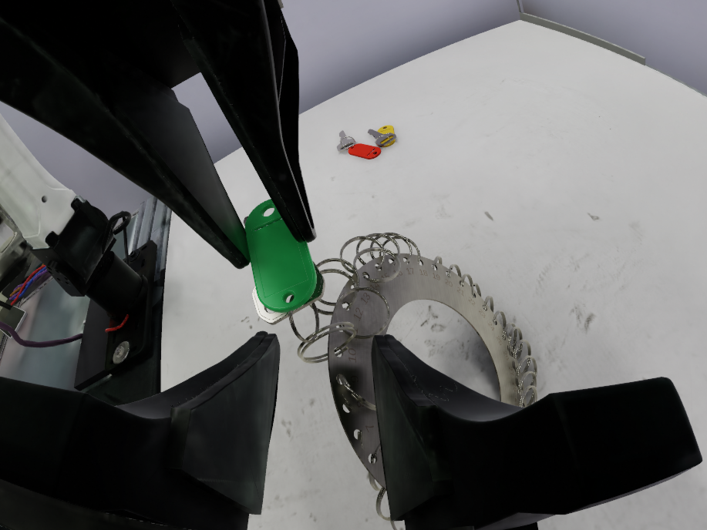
Say the depth of the red key tag at (366,149). A rough figure will do.
18 in
In this picture, how far from the camera is the grey round keyring at (402,283)? A rough figure will do.
8 in
Is the camera closer to the surface at (148,319) than to the surface at (70,70)? Answer yes or no.
no
am i right that the surface at (18,257) is further from camera than the surface at (223,100)
Answer yes or no.
yes
What distance separates the surface at (42,96) from the red key tag at (366,149)? A rough figure will do.
16 in
From this vantage point, how far off is the surface at (272,75)? A rough figure will do.
3 in
Would the surface at (42,96) be more than 5 in from the camera in this shot? Answer yes or no.
no
